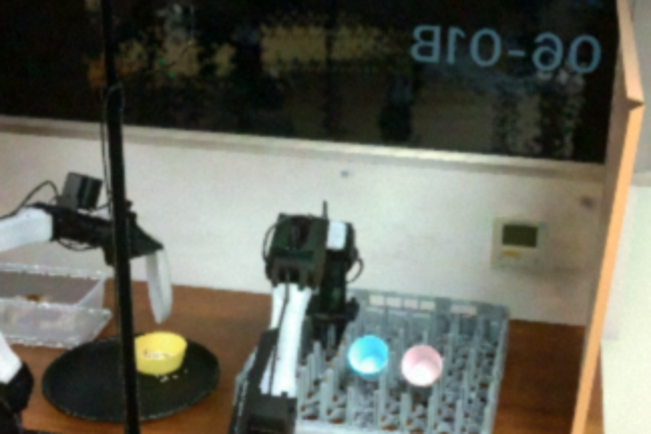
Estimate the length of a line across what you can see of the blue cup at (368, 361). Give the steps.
True span ~ 9.0 cm
Edge pixels: (368, 335), (368, 381)
Span in the image = 381 - 335 = 46 px
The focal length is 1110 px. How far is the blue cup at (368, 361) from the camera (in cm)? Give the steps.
Distance from the camera = focal length * true span / span in the image = 1110 * 9.0 / 46 = 217.2 cm
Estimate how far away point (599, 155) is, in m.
2.519
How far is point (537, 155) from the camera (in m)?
2.542
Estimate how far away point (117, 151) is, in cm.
176.6
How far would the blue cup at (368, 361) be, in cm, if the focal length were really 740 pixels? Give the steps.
Distance from the camera = focal length * true span / span in the image = 740 * 9.0 / 46 = 144.8 cm
